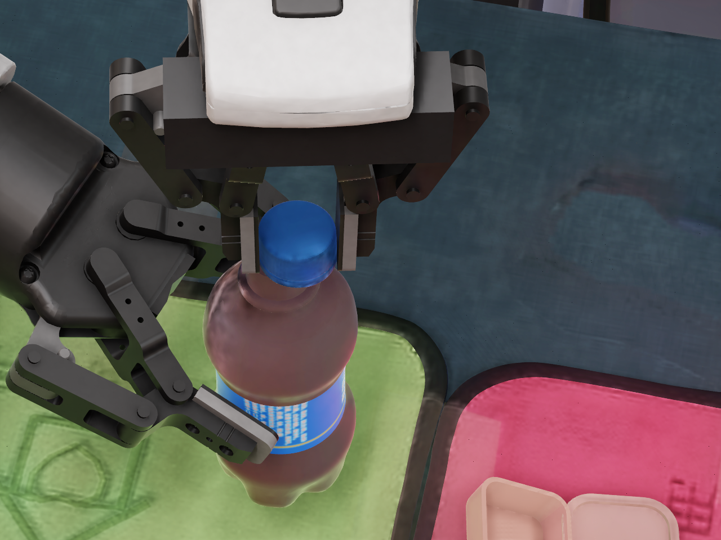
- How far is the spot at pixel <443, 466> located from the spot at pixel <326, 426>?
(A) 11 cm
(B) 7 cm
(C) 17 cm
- A
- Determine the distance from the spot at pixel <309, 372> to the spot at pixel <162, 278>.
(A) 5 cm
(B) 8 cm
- B
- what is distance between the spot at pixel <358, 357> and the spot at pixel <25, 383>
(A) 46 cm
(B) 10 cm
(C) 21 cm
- C
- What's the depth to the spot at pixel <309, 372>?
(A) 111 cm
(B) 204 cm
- A
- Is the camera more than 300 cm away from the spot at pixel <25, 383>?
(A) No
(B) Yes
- A
